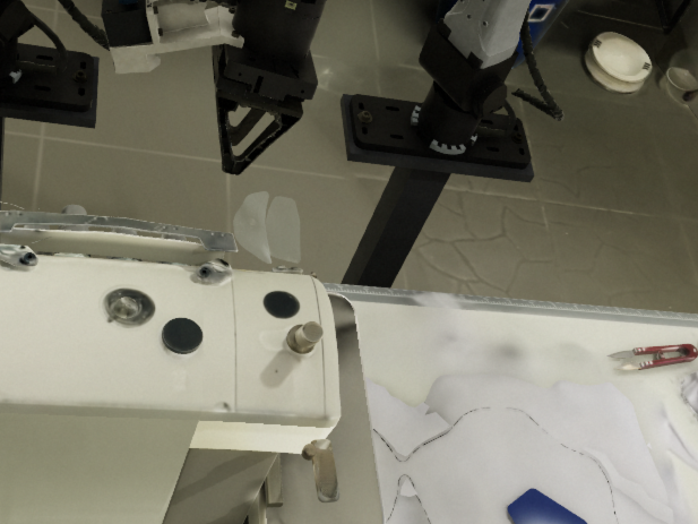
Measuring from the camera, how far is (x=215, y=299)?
0.688 metres

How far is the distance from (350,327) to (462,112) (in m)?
0.328

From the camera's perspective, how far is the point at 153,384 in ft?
2.115

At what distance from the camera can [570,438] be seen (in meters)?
0.975

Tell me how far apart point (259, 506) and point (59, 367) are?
0.200 meters

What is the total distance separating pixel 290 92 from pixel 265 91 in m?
0.017

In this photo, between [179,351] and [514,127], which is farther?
[514,127]

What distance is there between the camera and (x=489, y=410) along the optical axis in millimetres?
962

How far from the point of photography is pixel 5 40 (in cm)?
96.3

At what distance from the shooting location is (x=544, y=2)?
232.5cm

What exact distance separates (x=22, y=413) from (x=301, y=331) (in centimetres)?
16.5

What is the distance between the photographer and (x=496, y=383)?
0.998 metres

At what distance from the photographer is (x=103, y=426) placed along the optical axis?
2.133ft

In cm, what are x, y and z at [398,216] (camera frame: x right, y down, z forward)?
(5.8, -5.2, 124.3)

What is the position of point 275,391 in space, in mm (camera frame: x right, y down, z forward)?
(-45, 79, 665)

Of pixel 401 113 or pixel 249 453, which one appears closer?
pixel 249 453

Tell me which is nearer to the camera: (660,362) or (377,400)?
(377,400)

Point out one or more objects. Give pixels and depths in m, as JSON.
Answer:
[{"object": "sewing machine", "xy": [214, 386], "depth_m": 0.655}]
